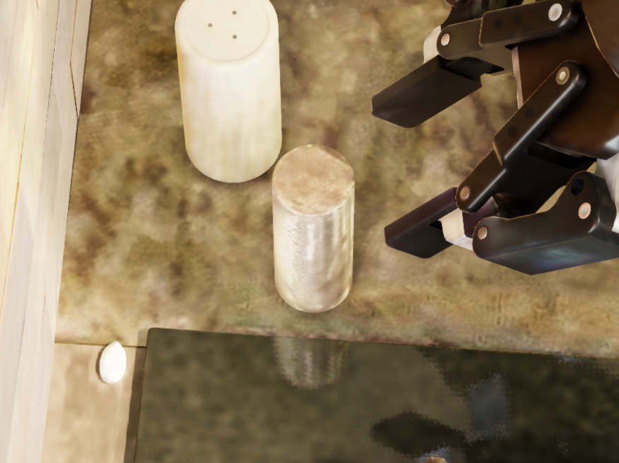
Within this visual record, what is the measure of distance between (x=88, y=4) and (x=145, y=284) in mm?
123

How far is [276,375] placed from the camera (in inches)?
43.39

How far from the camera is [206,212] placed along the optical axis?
1141 mm

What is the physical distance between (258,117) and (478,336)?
118 mm

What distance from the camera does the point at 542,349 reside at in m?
1.113

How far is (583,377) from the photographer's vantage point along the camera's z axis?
43.41 inches

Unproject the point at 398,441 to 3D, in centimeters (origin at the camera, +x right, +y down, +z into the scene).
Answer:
(3.3, 7.8, 109.0)

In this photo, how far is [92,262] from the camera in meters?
1.131

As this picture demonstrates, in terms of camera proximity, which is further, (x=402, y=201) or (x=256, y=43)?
(x=402, y=201)

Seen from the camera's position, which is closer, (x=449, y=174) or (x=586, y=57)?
(x=586, y=57)

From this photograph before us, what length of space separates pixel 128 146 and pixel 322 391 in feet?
0.434

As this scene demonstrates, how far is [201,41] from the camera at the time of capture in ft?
3.524

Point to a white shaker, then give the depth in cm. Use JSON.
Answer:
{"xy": [218, 68], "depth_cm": 106.8}

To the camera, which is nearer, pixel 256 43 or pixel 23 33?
pixel 23 33

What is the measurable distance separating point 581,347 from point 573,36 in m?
0.171

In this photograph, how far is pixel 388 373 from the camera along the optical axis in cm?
110.3

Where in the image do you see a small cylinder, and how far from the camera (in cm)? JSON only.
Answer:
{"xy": [327, 255], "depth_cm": 107.9}

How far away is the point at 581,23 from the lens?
0.982 m

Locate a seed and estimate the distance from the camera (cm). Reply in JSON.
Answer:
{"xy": [110, 374], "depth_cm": 110.5}

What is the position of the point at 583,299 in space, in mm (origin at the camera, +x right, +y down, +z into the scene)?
(104, 26, 1123)
